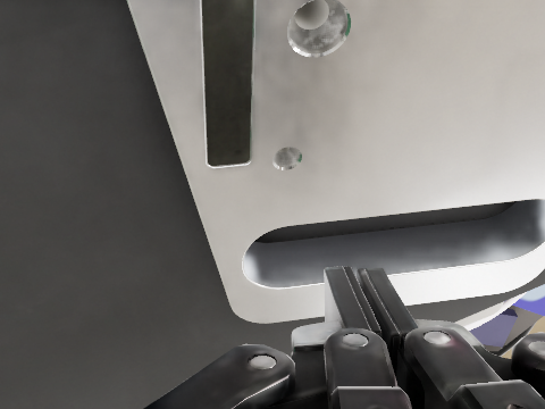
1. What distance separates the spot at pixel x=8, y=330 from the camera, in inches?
9.1 inches.
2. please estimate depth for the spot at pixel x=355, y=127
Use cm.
16.8 centimeters.
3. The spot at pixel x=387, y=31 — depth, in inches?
5.9 inches.
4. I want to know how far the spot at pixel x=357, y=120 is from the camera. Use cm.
16.7 centimeters.
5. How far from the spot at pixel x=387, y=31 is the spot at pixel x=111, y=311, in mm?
144 millimeters.
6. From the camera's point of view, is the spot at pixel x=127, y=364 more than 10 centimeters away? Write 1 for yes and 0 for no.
1
